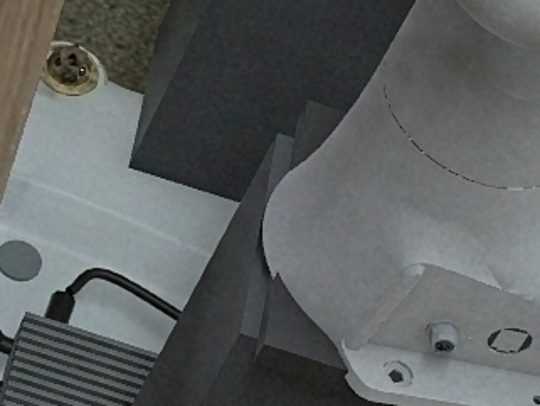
**Question:** distance camera the point at <234, 349>
Roughly is fine. Reply in plain English.
**Answer:** The point at <234, 349> sits 1.9 m from the camera.

**Question:** If you stretched a string from the point at <441, 154> straight to the point at <234, 349>, how long would it be? Roughly is fine. Reply in plain English.
**Answer:** distance from the point at <441, 154> to the point at <234, 349> is roughly 0.2 m

**Question:** How far away from the viewer does the point at <216, 213> sit? Roughly is fine. Reply in plain English.
**Answer:** The point at <216, 213> is at a depth of 2.5 m.

**Question:** Give me the range from the camera to the point at <71, 356>. Roughly is fine. Reply in plain English.
**Answer:** The estimated depth of the point at <71, 356> from the camera is 2.4 m.

**Question:** distance from camera to the point at <317, 344>? Roughly is fine. Reply in plain English.
**Answer:** The point at <317, 344> sits 1.8 m from the camera.

**Question:** distance from camera to the point at <404, 322>? Roughly is fine. Reply in plain English.
**Answer:** The point at <404, 322> sits 1.8 m from the camera.

